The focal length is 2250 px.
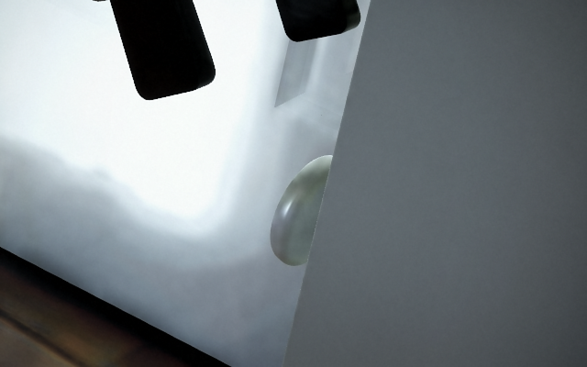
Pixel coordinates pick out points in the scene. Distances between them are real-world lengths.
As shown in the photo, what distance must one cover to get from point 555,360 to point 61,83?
0.79 meters

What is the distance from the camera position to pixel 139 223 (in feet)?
4.19

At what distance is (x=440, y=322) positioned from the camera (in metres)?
0.53

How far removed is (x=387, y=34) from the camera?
50.8cm

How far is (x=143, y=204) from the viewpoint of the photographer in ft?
4.17

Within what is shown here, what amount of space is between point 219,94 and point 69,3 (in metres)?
0.10

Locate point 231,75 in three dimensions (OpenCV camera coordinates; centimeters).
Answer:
(-3.3, -5.8, 120.7)

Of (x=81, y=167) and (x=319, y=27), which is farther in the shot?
(x=81, y=167)

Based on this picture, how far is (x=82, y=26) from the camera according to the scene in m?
1.25

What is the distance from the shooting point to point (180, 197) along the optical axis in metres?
1.25

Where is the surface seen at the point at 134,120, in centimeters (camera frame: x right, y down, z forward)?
(-8.8, -3.5, 125.1)

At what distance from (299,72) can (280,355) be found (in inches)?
6.68

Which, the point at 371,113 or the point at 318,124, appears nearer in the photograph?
the point at 371,113

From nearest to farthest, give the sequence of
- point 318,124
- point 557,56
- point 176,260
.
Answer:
point 557,56 < point 318,124 < point 176,260

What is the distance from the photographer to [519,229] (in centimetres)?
50.5

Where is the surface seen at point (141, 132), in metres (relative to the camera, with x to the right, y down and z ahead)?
(-0.084, -0.028, 1.252)

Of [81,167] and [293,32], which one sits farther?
[81,167]

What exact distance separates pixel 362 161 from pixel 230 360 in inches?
30.01

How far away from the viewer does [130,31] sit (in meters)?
0.55

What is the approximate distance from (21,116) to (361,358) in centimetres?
77.2

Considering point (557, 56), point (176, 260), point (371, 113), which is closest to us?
point (557, 56)

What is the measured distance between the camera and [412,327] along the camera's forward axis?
1.747 ft
